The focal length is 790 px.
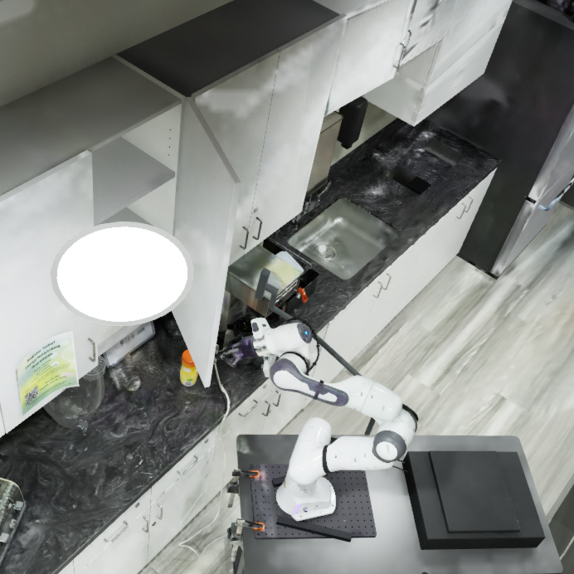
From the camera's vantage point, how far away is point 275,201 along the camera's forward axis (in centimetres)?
316.7

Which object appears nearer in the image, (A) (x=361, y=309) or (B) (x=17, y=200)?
(B) (x=17, y=200)

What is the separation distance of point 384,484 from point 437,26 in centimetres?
199.9

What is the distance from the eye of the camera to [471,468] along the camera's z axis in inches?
120.56

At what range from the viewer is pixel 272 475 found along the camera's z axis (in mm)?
3011

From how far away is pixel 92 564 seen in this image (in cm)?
294.2

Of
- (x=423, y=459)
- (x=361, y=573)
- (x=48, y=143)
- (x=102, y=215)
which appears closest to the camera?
(x=48, y=143)

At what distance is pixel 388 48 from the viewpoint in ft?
10.475

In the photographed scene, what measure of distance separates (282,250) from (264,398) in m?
0.703

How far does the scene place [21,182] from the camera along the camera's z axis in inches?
77.32

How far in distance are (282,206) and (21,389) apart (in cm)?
133.3

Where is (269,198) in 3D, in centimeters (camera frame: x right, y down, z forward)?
(-6.7, -34.5, 311.0)

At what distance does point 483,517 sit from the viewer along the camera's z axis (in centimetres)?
292.1

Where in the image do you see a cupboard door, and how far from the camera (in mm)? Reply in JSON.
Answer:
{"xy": [199, 162], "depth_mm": 2305}

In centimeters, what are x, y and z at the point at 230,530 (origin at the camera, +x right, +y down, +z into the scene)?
(-26.4, 113.2, 363.3)

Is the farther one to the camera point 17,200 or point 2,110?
point 2,110

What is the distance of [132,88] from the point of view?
231.5 centimetres

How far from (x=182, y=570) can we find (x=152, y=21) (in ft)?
7.856
